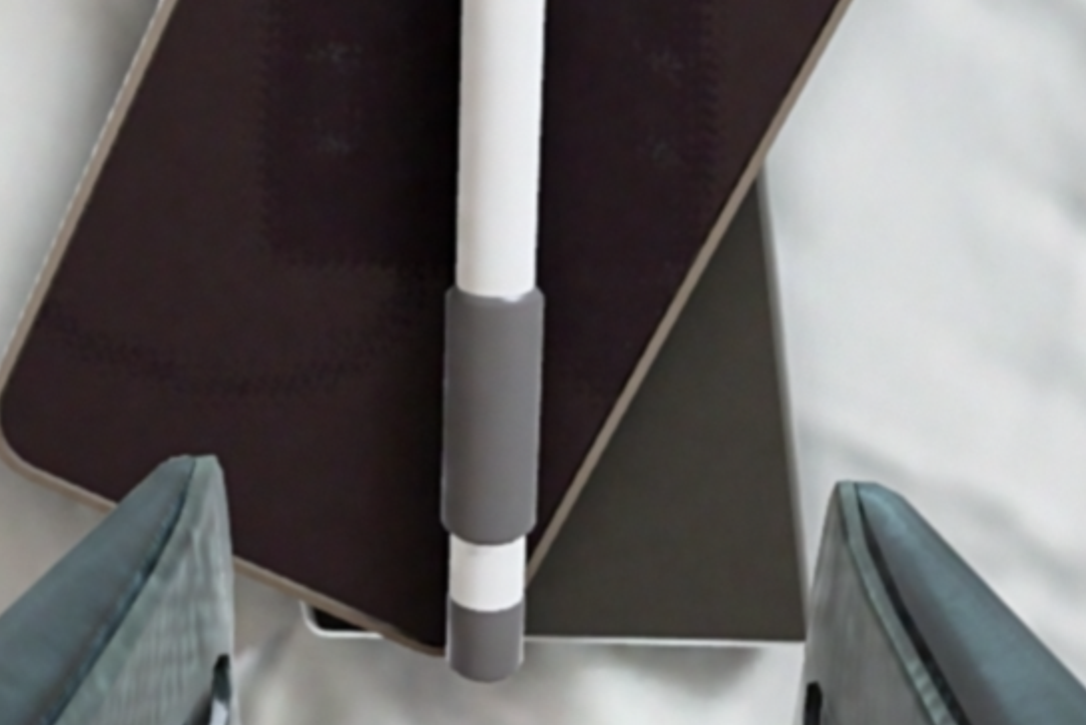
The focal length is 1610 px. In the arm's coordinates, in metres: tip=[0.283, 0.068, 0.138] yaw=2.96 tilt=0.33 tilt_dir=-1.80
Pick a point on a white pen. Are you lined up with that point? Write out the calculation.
White pen: at (510, 390)
Spot straight below the gripper: (506, 214)
Error right in the picture ≈ 0.001 m
Error up in the picture ≈ -0.021 m
Picture right, in the arm's axes = (cos(yaw), sin(yaw)) = (cos(2.96), sin(2.96)) = (-0.984, 0.181)
Picture up, in the arm's axes = (-sin(yaw), cos(yaw)) = (-0.181, -0.984)
Move = error right × picture right + error up × picture up = 0.001 × (-0.984, 0.181) + (-0.021) × (-0.181, -0.984) = (0.003, 0.021) m
Goal = tip + move = (0.283, 0.068) + (0.003, 0.021) = (0.286, 0.089) m
Distance to move = √(0.003² + 0.021²) = 0.021 m
Lined up (within 0.02 m)? 0.021 ≥ 0.02, so no
